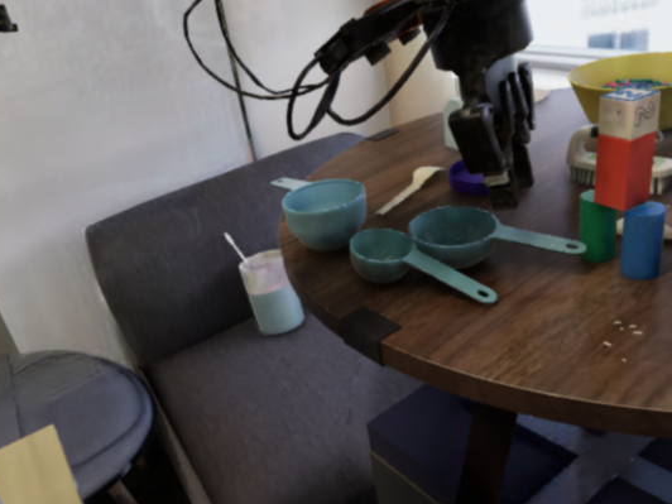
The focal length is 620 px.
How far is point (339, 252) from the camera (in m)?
0.67
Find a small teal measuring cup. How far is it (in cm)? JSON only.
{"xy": [390, 263], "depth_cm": 56.6}
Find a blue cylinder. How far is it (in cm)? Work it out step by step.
Pixel: (639, 263)
Endpoints: (638, 280), (646, 202)
Span in the image = sqrt((646 - 638)**2 + (280 - 202)**2) = 78 px
Physical span ~ 6.5 cm
Distance from the camera = focal length * physical span / span in the image = 620 * 6.5 / 78 = 51.7 cm
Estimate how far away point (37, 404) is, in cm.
164.1
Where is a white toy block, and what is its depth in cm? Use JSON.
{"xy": [628, 124], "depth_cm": 47.3}
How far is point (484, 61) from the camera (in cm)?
47.1
